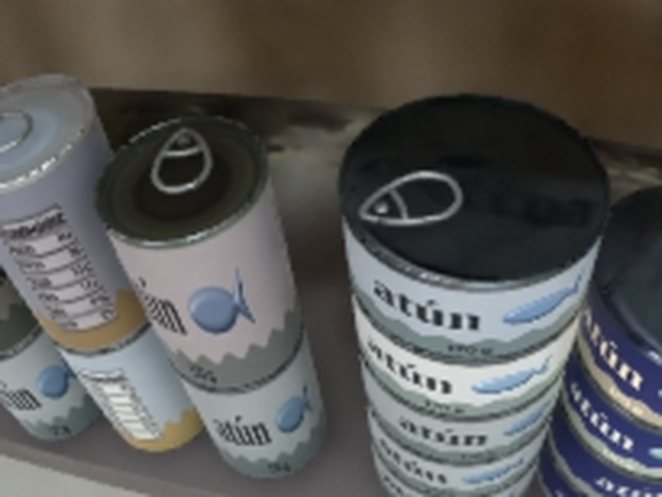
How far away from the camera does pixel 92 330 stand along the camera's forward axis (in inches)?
11.85

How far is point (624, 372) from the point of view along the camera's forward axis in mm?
236

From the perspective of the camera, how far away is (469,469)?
292mm

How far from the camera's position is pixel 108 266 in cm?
28.4

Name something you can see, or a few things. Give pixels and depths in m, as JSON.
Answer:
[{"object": "tall fish tin", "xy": [195, 224], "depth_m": 0.242}]

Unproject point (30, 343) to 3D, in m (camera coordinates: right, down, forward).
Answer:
(-0.142, 0.041, 0.339)

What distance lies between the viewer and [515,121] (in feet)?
0.81

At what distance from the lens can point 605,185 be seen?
0.725ft

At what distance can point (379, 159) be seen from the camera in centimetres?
24.0

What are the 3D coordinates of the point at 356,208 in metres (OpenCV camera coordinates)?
(0.008, -0.012, 0.227)

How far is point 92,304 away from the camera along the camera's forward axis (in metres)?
0.29
